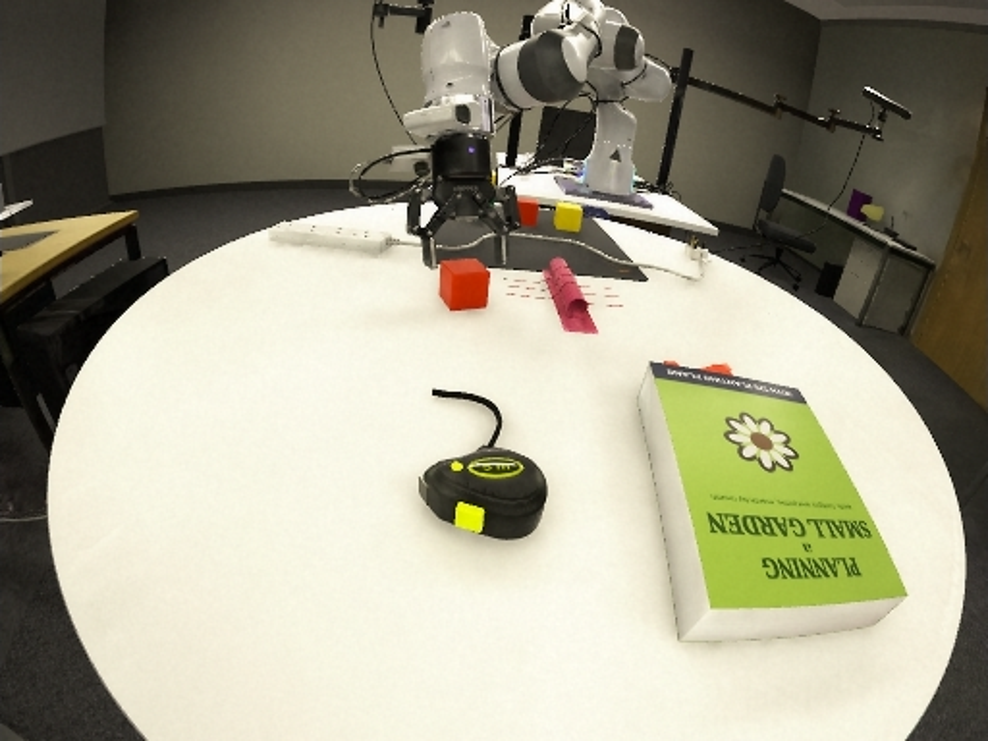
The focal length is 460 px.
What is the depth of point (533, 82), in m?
0.489
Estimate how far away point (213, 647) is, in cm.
19.7
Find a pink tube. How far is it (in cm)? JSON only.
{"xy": [558, 273], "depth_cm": 64.7}
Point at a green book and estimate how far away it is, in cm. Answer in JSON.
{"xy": [730, 527], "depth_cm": 25.9}
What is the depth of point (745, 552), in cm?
24.2
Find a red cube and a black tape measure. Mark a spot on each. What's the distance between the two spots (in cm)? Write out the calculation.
Red cube: pixel (471, 294), depth ~ 56.2 cm
Black tape measure: pixel (466, 483), depth ~ 28.7 cm
Gap in the image plane ~ 16.6 cm
Depth gap = 56.2 - 28.7 = 27.5 cm
Distance = sqrt(gap in the image plane**2 + depth gap**2) = sqrt(16.6**2 + 27.5**2) = 32.1 cm
